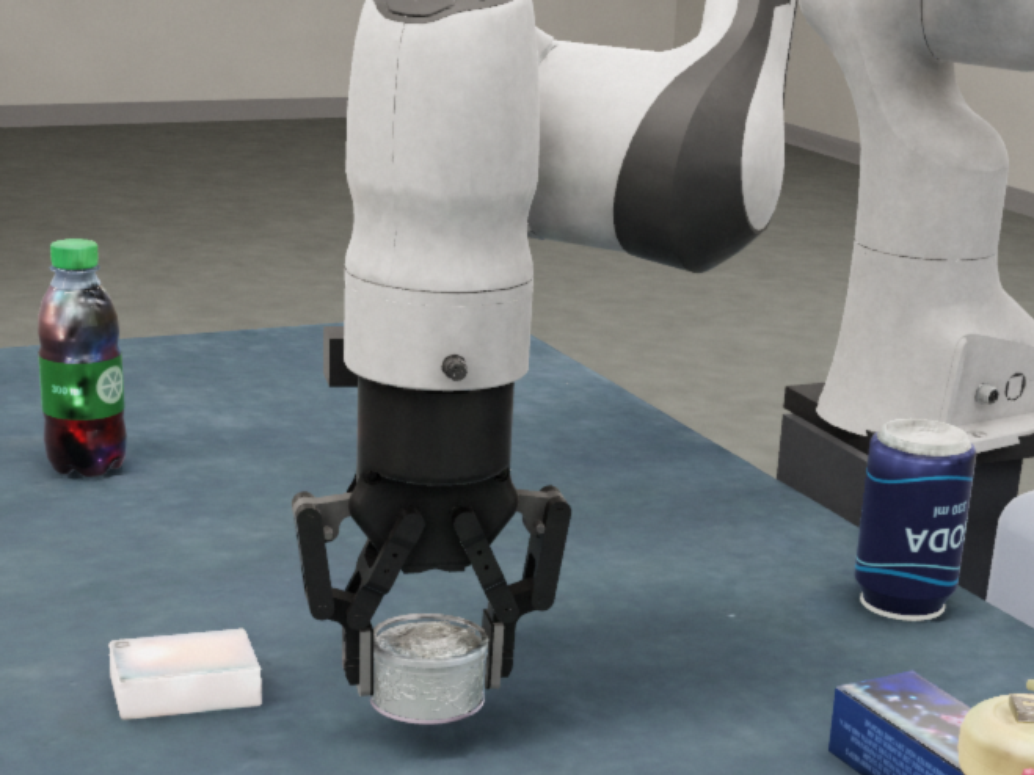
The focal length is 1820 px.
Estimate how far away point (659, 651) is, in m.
1.06
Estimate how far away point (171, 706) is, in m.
0.95
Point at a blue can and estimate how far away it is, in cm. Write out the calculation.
Pixel: (907, 542)
Opposite edges: (900, 619), (926, 419)
Span in the image = sqrt((926 - 900)**2 + (619 - 419)**2) = 202 px
Real span ~ 12.5 cm
Distance = focal length * real span / span in the image = 1820 * 12.5 / 202 = 112.6 cm
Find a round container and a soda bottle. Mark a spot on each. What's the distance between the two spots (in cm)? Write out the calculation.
Round container: pixel (425, 708), depth ~ 91.2 cm
Soda bottle: pixel (83, 345), depth ~ 123.1 cm
Offset across the image ~ 34.6 cm
Depth offset = 123.1 - 91.2 = 31.9 cm
Straight-line distance = sqrt(offset across the image**2 + depth offset**2) = sqrt(34.6**2 + 31.9**2) = 47.1 cm
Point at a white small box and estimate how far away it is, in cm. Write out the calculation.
Pixel: (198, 678)
Opposite edges: (111, 680), (258, 666)
Span in the image = sqrt((258 - 111)**2 + (680 - 666)**2) = 148 px
Real span ~ 7.7 cm
Distance = focal length * real span / span in the image = 1820 * 7.7 / 148 = 94.7 cm
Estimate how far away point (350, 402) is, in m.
1.47
